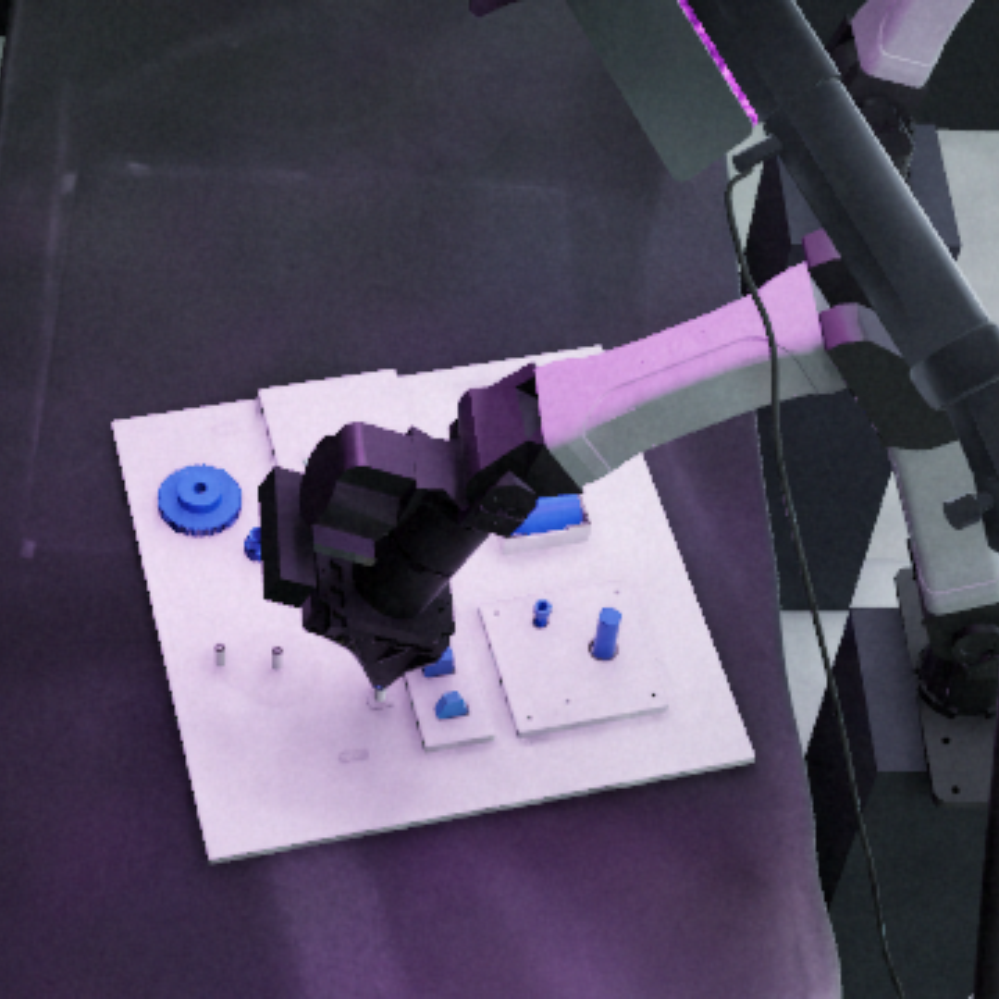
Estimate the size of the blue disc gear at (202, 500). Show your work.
Actual span ≈ 6.0 cm
Opposite edges: (158, 500), (240, 500)
Span in pixels = 240 - 158 = 82 px
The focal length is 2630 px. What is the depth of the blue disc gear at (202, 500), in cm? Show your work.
Depth = focal length × actual span / span in pixels = 2630 × 6.0 / 82 = 192.4 cm
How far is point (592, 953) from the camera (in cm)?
173.4
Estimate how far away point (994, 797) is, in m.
1.376
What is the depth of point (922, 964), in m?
2.066
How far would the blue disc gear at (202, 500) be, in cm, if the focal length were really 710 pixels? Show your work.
Depth = focal length × actual span / span in pixels = 710 × 6.0 / 82 = 52.0 cm
